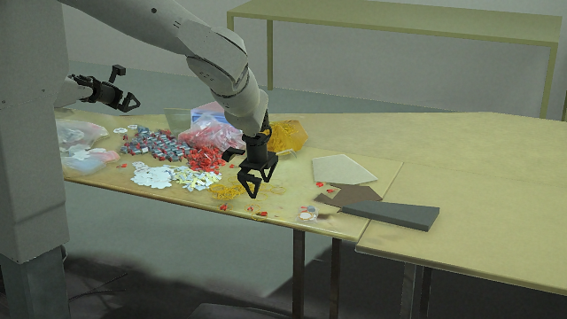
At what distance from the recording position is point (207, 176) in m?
2.18

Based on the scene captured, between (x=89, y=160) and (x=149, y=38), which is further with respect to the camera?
(x=89, y=160)

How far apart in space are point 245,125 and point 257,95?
0.14 metres

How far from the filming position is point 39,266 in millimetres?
1819

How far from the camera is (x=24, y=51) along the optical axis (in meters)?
1.59

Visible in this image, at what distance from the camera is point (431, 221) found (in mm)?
1904

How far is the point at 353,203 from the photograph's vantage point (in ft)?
6.69

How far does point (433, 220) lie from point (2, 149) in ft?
3.73

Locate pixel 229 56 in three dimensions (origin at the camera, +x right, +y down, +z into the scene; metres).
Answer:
(-0.107, -0.207, 1.386)

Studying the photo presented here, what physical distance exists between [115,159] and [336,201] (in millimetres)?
768

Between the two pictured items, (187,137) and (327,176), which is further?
(187,137)

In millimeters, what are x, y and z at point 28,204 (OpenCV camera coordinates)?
(-627, 110, 1705)

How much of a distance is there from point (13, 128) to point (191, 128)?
95.2 cm

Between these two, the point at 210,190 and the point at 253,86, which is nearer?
the point at 253,86

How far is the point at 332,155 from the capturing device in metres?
2.35

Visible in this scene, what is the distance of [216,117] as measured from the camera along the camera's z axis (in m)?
2.58

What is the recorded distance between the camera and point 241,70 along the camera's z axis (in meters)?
1.43

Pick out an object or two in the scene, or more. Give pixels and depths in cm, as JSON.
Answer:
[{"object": "brown card", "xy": [342, 199], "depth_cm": 205.9}, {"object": "clear kit bag", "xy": [304, 212], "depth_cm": 196.8}]
